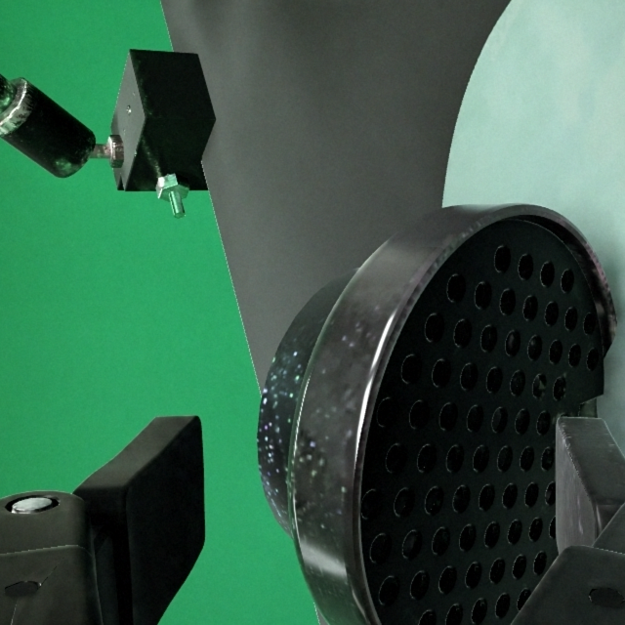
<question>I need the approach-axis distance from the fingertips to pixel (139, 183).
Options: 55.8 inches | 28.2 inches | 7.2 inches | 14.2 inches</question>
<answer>14.2 inches</answer>
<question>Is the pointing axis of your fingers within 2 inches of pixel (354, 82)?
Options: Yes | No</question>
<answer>No</answer>
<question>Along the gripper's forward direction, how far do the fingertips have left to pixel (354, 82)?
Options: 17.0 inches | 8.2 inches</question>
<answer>8.2 inches</answer>
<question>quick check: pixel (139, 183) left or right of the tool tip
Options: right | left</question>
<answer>left</answer>
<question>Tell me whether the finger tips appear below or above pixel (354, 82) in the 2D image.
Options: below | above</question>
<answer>below</answer>
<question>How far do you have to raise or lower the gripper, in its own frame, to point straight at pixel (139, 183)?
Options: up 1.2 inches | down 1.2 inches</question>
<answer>up 1.2 inches</answer>
